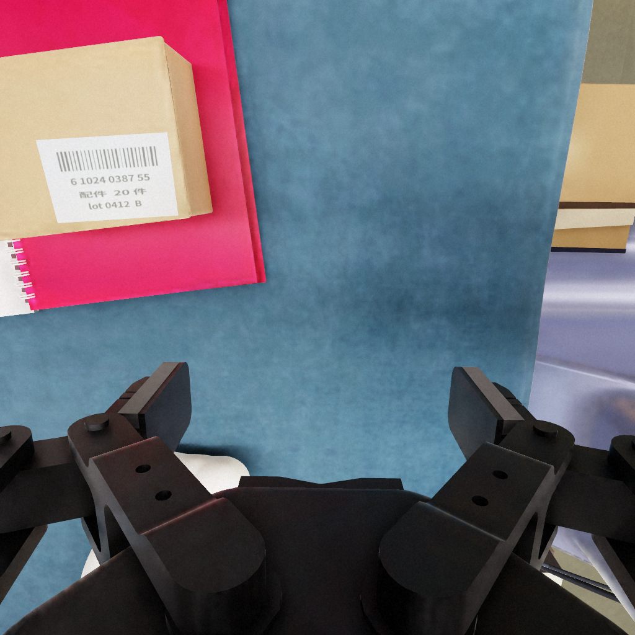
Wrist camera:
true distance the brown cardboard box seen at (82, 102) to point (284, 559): 248 mm
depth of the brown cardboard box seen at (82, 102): 231 mm
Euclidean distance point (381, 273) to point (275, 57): 157 mm
